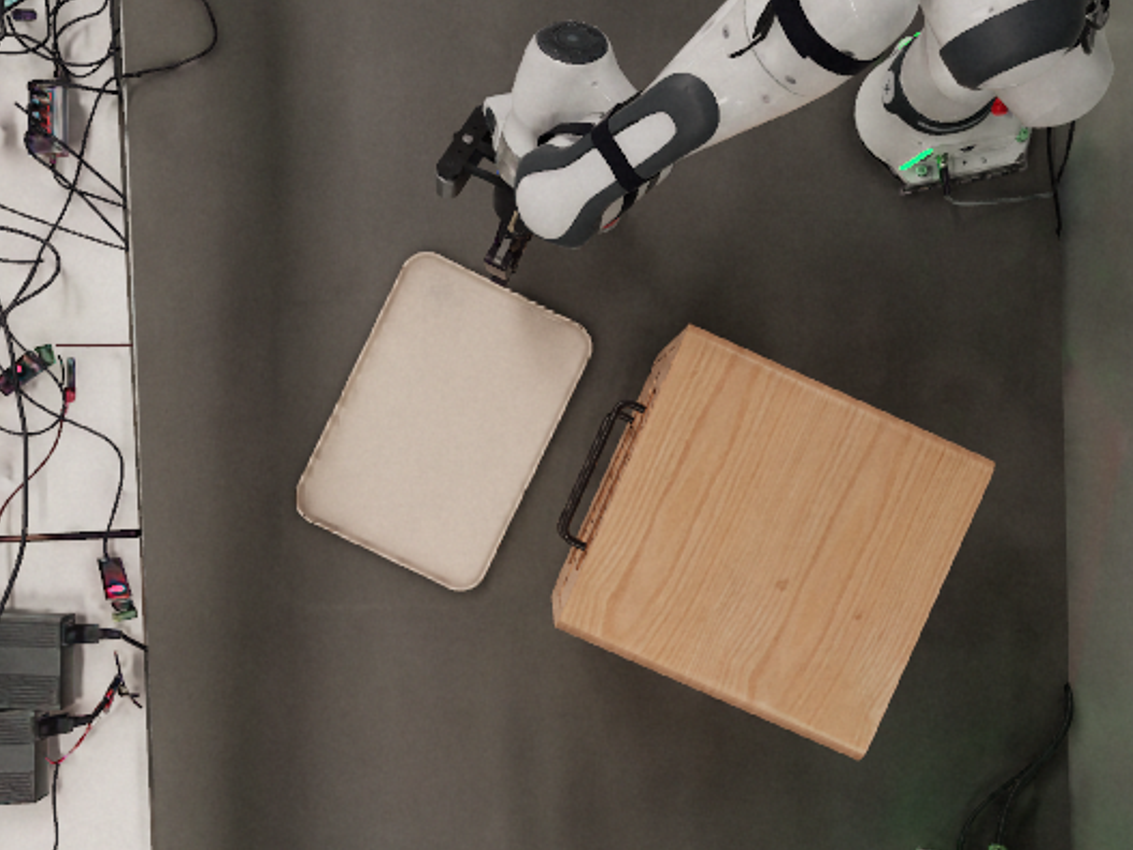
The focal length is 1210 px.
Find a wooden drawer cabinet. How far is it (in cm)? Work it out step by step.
Location: (783, 515)
Edge pixels: (585, 458), (928, 613)
Size in the image = √((928 − 585)² + (613 − 458)²) = 376 px
Real size ≈ 39.0 cm
Depth = focal length × real size ÷ size in the image = 1210 × 39.0 ÷ 376 = 125.5 cm
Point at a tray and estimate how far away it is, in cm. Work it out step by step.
Location: (480, 435)
Edge pixels: (350, 376), (537, 467)
Size in the image = √((537 − 350)² + (467 − 376)²) = 208 px
Real size ≈ 26.6 cm
Depth = focal length × real size ÷ size in the image = 1210 × 26.6 ÷ 208 = 154.7 cm
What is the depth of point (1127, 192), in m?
1.399
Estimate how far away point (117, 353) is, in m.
1.569
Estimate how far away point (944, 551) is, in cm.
124.5
